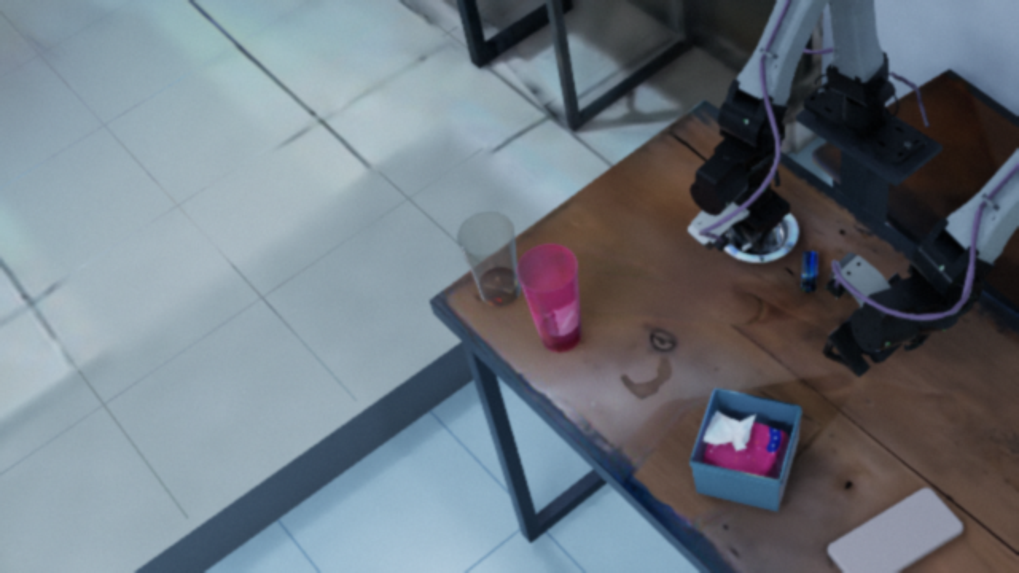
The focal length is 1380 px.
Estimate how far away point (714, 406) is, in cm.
183.5
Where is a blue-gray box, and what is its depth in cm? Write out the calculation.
Location: (760, 497)
Edge pixels: (731, 501), (757, 396)
Apparent span = √((757 − 731)² + (501 − 396)²) = 108 px
True span ≈ 14.2 cm
Depth = focal length × true span / apparent span = 1380 × 14.2 / 108 = 181.4 cm
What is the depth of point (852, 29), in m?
1.927
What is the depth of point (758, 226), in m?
1.957
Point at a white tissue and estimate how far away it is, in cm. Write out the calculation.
Location: (718, 432)
Edge pixels: (710, 423), (749, 433)
Apparent span = √((749 − 710)² + (433 − 423)²) = 40 px
True span ≈ 5.2 cm
Depth = focal length × true span / apparent span = 1380 × 5.2 / 40 = 179.4 cm
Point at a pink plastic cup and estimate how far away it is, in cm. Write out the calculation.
Location: (545, 272)
Edge pixels: (528, 306), (579, 289)
Apparent span = √((579 − 528)² + (306 − 289)²) = 54 px
True span ≈ 7.6 cm
Depth = focal length × true span / apparent span = 1380 × 7.6 / 54 = 194.2 cm
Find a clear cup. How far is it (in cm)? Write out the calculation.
Location: (495, 258)
Edge pixels: (482, 211), (494, 306)
Apparent span = √((494 − 482)² + (306 − 211)²) = 96 px
True span ≈ 14.9 cm
Depth = focal length × true span / apparent span = 1380 × 14.9 / 96 = 214.2 cm
